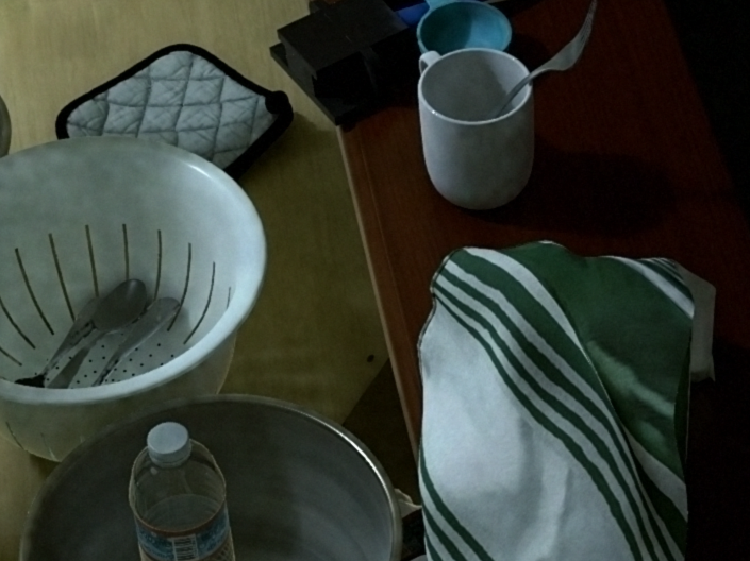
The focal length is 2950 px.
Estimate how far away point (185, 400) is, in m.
2.06
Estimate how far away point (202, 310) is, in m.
2.25
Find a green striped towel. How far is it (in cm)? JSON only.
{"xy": [537, 325], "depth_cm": 187.3}
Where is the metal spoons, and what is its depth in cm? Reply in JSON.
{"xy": [117, 308], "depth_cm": 226.3}
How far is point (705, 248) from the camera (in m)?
2.12
